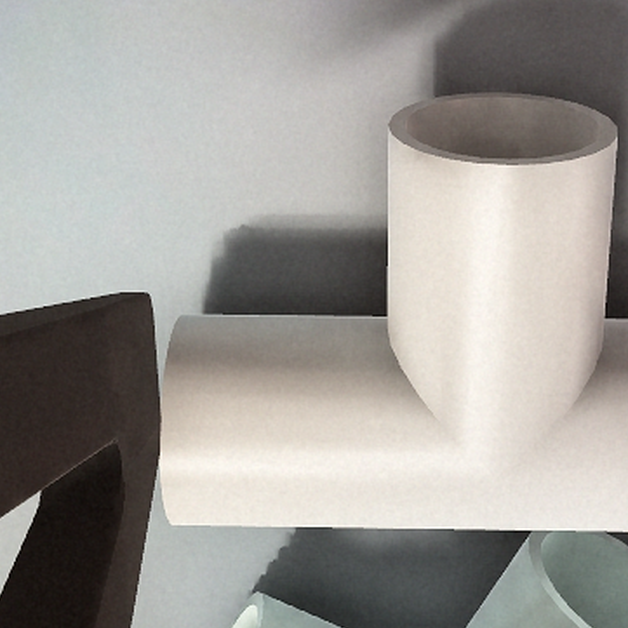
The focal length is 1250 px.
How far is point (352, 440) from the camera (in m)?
0.13
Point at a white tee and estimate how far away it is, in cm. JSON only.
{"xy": [418, 402], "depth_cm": 13.3}
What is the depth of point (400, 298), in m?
0.13
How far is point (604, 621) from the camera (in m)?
0.16
